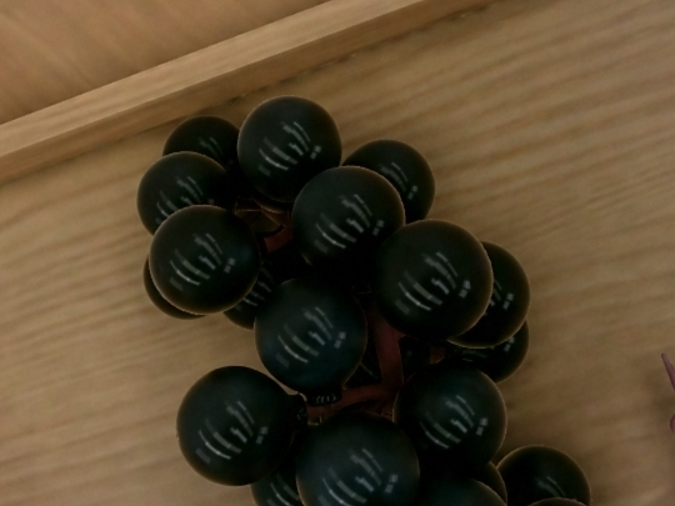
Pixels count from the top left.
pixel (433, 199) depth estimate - 19 centimeters
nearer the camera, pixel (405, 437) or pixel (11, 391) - pixel (405, 437)
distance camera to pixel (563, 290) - 20 centimeters
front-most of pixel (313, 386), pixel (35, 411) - pixel (313, 386)
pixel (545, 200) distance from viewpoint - 21 centimeters
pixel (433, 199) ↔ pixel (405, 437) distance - 6 centimeters
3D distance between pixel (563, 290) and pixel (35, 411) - 13 centimeters
